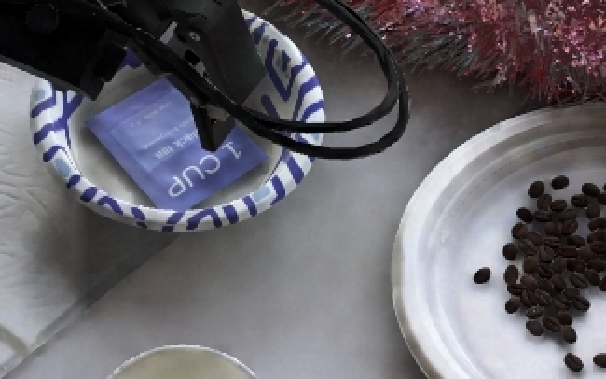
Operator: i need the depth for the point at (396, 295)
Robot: roughly 2.4 m
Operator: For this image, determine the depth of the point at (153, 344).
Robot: roughly 2.4 m
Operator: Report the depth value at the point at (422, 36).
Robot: roughly 2.5 m
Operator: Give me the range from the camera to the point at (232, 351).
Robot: roughly 2.4 m
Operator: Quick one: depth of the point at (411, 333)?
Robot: roughly 2.4 m
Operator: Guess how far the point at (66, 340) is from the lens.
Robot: roughly 2.4 m
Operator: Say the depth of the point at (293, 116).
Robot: roughly 2.5 m
